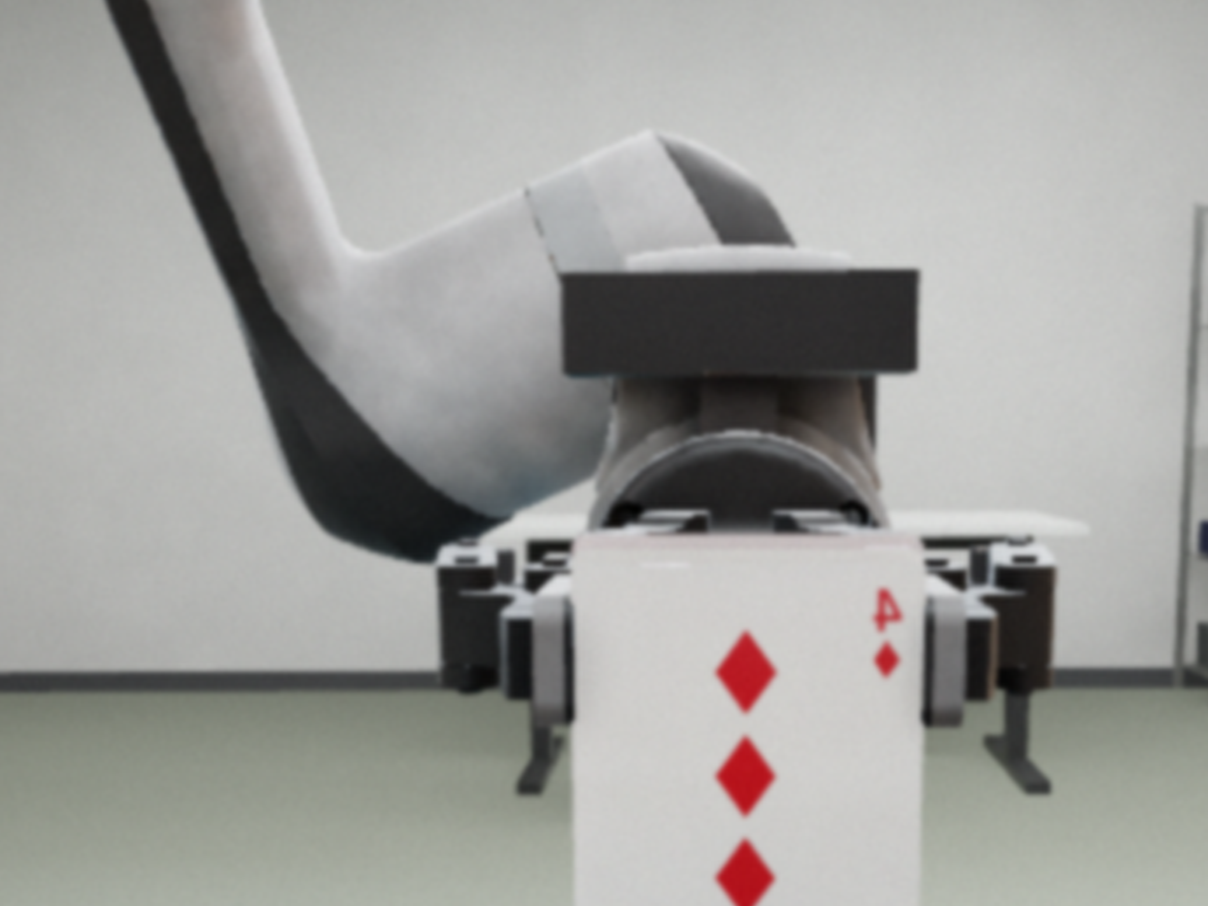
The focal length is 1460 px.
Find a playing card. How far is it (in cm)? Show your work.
Location: (737, 778)
Opposite edges: (574, 822), (920, 822)
Size in the image = 920 - 574 = 346 px
True size ~ 5.7 cm
Distance = focal length * true size / size in the image = 1460 * 5.7 / 346 = 24.1 cm
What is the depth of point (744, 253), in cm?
39.2
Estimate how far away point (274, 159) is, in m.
0.418
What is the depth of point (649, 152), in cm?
45.1
